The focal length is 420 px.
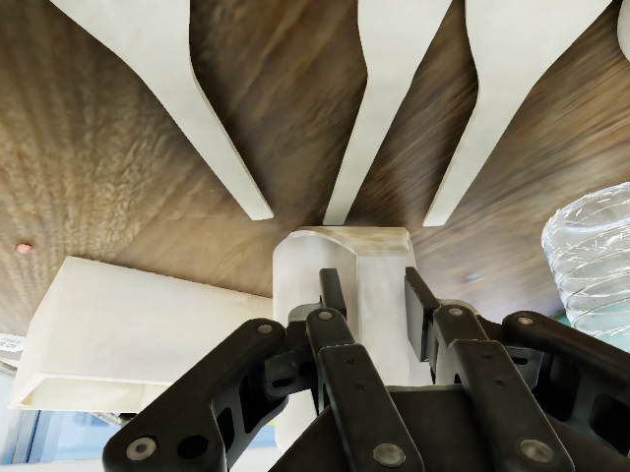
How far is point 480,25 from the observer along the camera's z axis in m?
0.109

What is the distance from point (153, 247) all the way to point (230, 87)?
118mm

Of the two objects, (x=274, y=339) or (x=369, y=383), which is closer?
(x=369, y=383)

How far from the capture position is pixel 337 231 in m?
0.180

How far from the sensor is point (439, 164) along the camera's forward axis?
0.555ft

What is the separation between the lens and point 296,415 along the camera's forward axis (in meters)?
0.173

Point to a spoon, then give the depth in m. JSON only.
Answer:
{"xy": [509, 58], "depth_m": 0.117}

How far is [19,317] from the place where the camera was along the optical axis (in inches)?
11.75

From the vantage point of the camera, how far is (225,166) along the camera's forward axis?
0.149m

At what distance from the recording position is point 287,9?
108 mm

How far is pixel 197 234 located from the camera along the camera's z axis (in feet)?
0.680

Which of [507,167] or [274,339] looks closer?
[274,339]

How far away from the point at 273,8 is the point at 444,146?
0.272ft

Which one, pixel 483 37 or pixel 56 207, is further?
pixel 56 207

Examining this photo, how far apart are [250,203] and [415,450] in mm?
124

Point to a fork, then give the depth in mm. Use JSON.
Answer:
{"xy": [388, 51], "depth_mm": 114}

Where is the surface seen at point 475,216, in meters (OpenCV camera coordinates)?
(0.079, -0.009, 0.208)

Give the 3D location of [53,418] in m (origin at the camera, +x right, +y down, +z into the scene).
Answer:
(-0.844, 0.589, 1.323)

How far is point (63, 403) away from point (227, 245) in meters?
0.191
